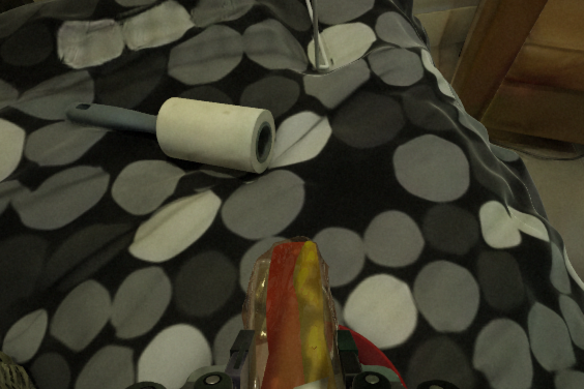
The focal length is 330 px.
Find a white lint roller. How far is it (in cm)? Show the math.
Pixel: (174, 129)
Edge pixels: (164, 154), (175, 97)
Size in the image = √((175 - 164)² + (154 - 97)²) = 58 px
Real size ≈ 5.7 cm
Distance = focal length × real size / size in the image = 330 × 5.7 / 58 = 32.4 cm
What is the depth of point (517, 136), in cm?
136.8
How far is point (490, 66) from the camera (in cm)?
105.6
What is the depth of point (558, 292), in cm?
29.1
